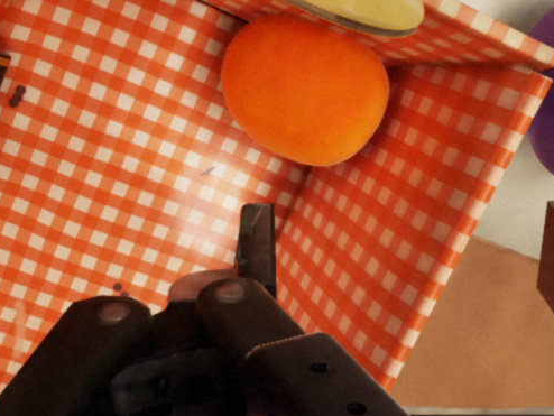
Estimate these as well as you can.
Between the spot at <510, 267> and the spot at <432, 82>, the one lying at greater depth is the spot at <510, 267>.
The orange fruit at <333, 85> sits 24.0 centimeters from the camera.
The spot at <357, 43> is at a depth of 25.1 centimeters.
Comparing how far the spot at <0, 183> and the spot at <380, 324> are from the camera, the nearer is the spot at <380, 324>.
